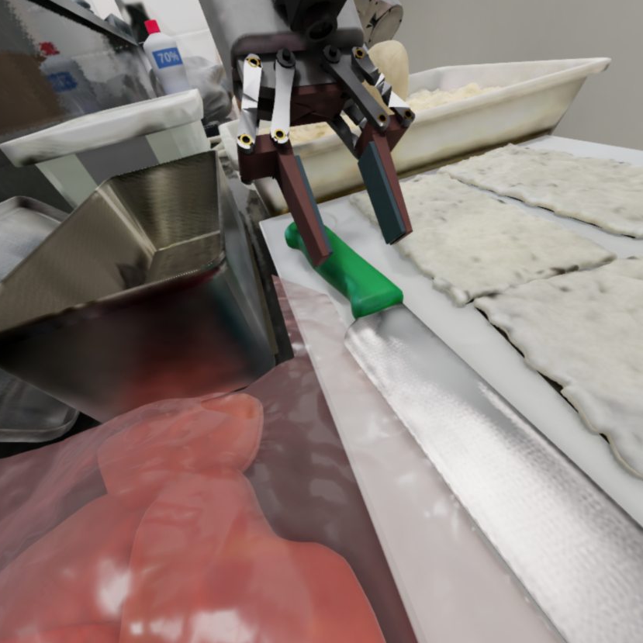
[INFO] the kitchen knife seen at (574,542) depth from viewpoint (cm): 8.5
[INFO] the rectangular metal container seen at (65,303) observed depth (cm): 14.0
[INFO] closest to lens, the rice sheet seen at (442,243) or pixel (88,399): pixel (88,399)
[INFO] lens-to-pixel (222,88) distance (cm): 95.9
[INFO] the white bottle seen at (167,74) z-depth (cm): 67.9
